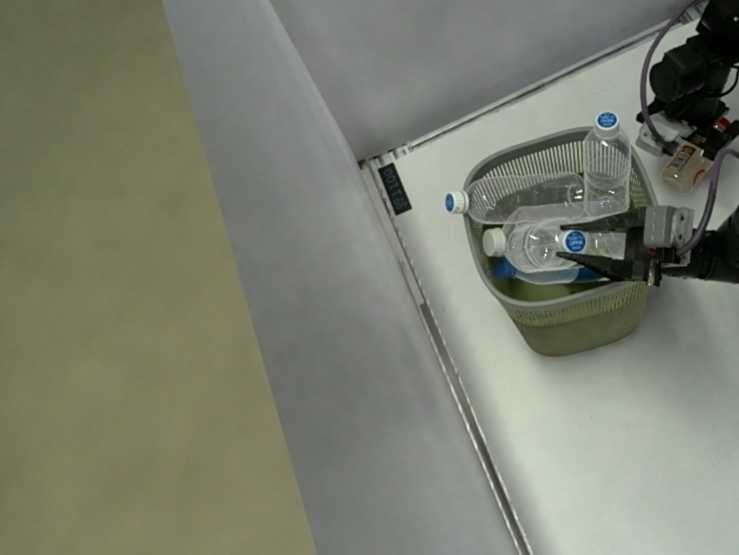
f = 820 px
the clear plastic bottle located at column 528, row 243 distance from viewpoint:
1.03 meters
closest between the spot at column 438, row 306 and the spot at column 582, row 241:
The spot at column 582, row 241
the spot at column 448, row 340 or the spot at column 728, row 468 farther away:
The spot at column 448, row 340
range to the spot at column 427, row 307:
1.45 meters
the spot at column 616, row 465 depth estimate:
1.24 meters
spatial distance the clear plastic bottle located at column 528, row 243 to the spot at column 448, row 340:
0.40 meters
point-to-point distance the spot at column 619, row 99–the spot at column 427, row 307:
0.52 meters
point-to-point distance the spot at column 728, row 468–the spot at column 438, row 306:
0.53 meters
